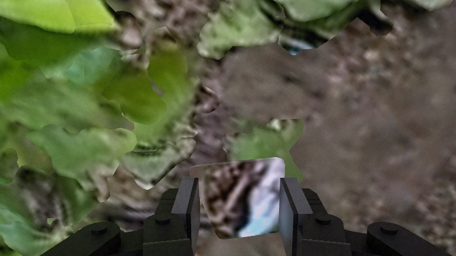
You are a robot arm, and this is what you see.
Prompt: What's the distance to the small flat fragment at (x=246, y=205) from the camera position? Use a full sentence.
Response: The small flat fragment at (x=246, y=205) appears at a camera distance of 16.4 centimetres.

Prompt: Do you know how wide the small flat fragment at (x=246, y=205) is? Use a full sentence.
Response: Measured across, the small flat fragment at (x=246, y=205) comes to 3.2 centimetres.

